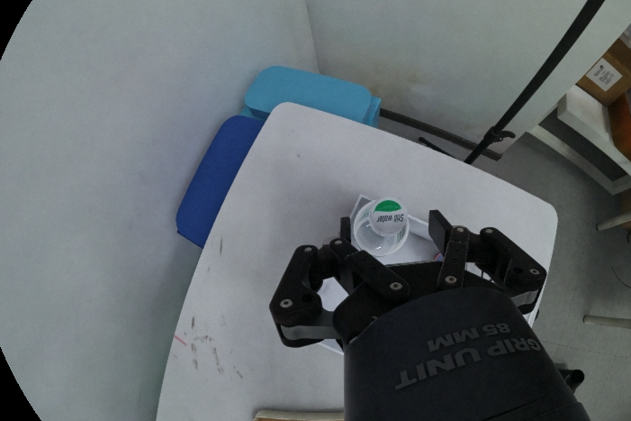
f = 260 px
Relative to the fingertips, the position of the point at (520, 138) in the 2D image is higher.
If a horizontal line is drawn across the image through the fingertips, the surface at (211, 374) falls below it.
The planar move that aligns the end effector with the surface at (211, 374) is 276 mm left and 319 mm down.
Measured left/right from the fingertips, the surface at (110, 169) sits 405 mm left.
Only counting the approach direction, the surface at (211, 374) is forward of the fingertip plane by 25 mm.
